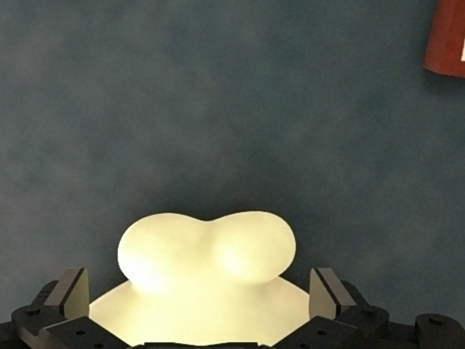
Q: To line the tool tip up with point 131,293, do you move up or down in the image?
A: It's down.
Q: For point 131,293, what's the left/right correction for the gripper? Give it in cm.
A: For point 131,293: 3.3 cm to the left.
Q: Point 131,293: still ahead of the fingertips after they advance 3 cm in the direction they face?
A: Yes
